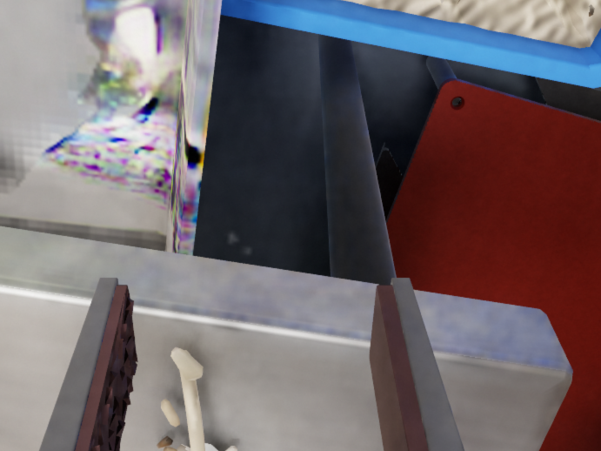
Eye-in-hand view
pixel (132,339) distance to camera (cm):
15.0
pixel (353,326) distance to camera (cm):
29.0
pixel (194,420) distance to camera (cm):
27.7
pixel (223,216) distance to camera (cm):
107.8
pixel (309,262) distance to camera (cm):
111.1
